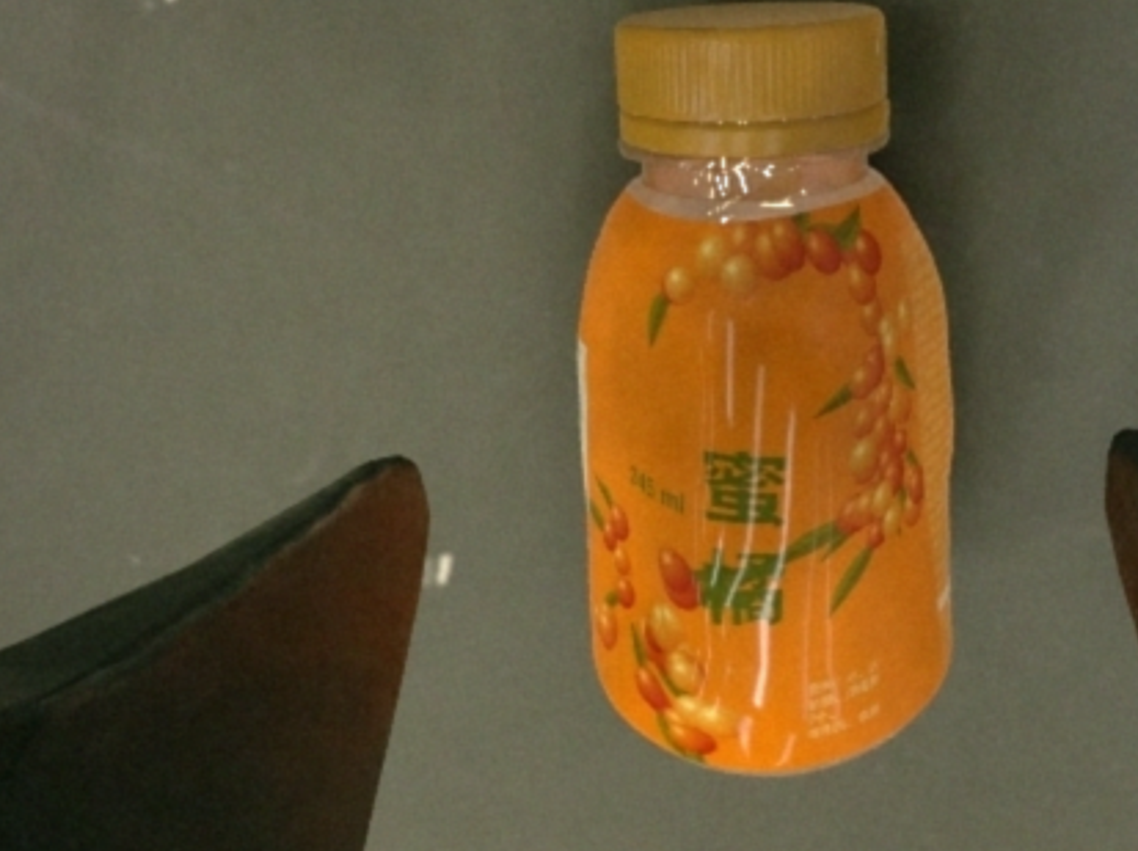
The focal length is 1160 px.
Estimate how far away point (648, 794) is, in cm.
26.9
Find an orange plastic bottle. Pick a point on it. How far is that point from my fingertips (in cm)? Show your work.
Where the fingertips would meet: pixel (763, 432), depth ≈ 14.0 cm
Orange plastic bottle: pixel (825, 488), depth ≈ 16.4 cm
Ahead = object depth - fingertip depth = 16.4 - 14.0 = 2.4 cm
Right of the fingertips ≈ 1.0 cm
Down from the fingertips ≈ 1.1 cm
Straight-line distance = √(ahead² + right² + down²) = √(2.4² + 1.0² + 1.1²) = 2.8 cm
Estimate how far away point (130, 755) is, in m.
0.084
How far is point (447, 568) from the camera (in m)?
0.245
